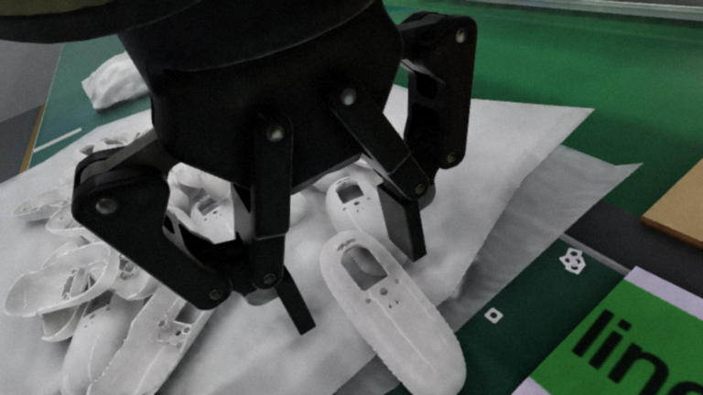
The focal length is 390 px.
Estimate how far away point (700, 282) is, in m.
0.183
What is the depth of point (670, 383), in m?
0.152
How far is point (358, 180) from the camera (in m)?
0.274
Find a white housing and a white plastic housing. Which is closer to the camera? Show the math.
White housing: at (46, 295), depth ≈ 26.8 cm
White plastic housing: at (416, 336), depth ≈ 17.1 cm
Compare the depths: 17.1 < 26.8
Closer to the camera: white plastic housing
